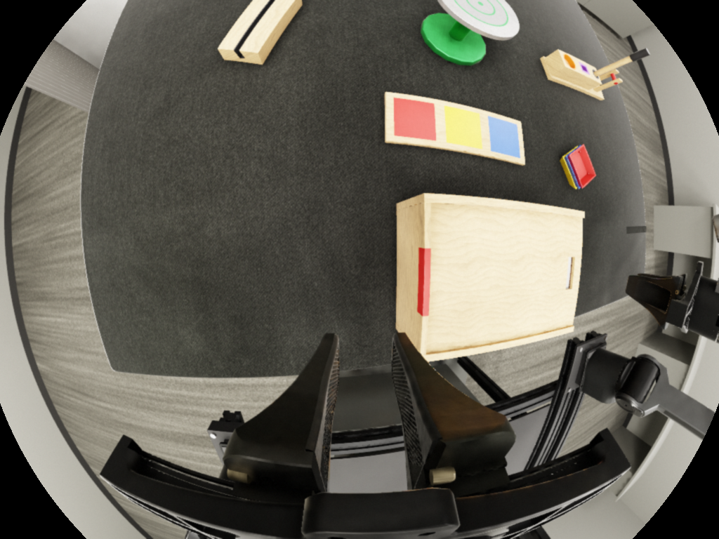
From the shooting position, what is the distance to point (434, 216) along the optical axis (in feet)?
0.724

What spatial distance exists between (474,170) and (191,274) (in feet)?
1.277

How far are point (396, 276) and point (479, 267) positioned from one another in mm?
110

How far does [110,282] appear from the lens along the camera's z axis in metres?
0.271

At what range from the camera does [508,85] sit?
0.296m

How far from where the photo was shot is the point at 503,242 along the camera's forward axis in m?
0.233

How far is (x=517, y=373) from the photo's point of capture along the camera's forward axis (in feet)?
4.156

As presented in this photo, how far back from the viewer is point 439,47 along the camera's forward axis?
26.4 cm

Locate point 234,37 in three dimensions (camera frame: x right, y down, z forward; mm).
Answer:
(-159, -296, 218)

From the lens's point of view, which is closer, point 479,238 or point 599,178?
point 479,238

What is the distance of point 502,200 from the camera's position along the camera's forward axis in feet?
0.723

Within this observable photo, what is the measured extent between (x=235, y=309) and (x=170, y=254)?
115 millimetres

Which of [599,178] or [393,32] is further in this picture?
[599,178]

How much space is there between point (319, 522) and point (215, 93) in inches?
15.56

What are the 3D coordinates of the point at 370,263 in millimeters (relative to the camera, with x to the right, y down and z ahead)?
(13, -7, 312)

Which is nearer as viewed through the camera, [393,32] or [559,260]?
[559,260]

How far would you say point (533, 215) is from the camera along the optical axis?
9.17 inches

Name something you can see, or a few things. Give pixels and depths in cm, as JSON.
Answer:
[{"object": "wooden box", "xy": [409, 242], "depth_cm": 25.9}, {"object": "round turntable", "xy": [460, 34], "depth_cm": 24.8}, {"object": "rectangular board", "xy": [420, 112], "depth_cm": 28.3}, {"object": "rack", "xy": [571, 77], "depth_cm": 27.5}, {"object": "red dish", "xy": [580, 171], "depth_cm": 31.2}]
